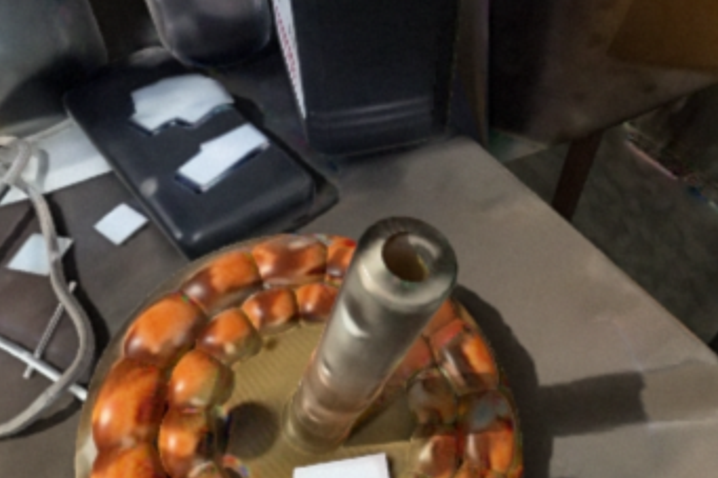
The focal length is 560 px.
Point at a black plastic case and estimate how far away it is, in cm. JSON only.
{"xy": [232, 209], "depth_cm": 24.1}
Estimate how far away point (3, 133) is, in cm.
28.8
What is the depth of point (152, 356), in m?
0.161
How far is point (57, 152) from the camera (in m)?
0.294
